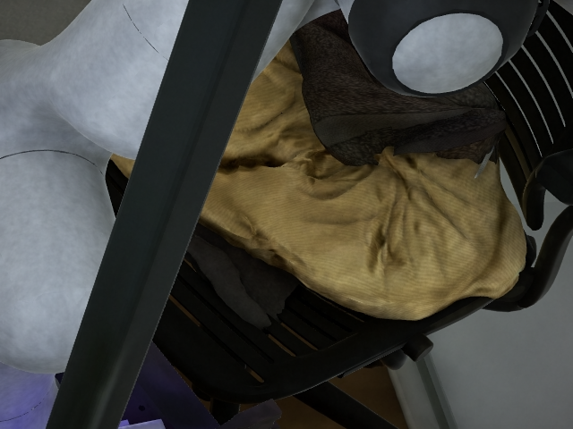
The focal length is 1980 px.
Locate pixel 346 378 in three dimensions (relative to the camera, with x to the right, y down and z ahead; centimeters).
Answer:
(8.1, 22.0, 265.2)

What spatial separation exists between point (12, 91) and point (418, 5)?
0.302 meters

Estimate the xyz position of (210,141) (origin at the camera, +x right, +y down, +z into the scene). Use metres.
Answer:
(-0.030, -0.029, 0.792)

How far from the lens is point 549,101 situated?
2.071 m

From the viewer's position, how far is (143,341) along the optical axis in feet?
2.959

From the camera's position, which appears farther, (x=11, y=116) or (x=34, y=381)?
(x=34, y=381)

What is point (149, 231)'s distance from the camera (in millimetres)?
829

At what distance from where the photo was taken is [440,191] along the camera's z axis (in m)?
2.103

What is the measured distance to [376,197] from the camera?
2107 millimetres

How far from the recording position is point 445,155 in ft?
6.950

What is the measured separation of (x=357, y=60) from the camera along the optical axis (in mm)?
2083

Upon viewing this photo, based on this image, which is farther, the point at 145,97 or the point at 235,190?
the point at 235,190

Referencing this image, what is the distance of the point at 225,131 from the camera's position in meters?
0.794

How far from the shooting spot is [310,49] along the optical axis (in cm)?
210.1

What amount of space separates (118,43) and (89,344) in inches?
13.80

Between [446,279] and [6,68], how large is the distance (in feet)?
2.815

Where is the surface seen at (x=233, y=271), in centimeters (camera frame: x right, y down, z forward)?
(-5.6, 6.0, 207.6)

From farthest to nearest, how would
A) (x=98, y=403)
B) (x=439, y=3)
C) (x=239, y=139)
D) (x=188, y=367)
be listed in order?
(x=239, y=139) > (x=188, y=367) > (x=439, y=3) > (x=98, y=403)

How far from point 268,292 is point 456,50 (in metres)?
0.956

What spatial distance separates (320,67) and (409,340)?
0.302 meters

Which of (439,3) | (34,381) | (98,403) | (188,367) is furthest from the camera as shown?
(188,367)

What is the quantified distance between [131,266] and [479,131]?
1261 millimetres
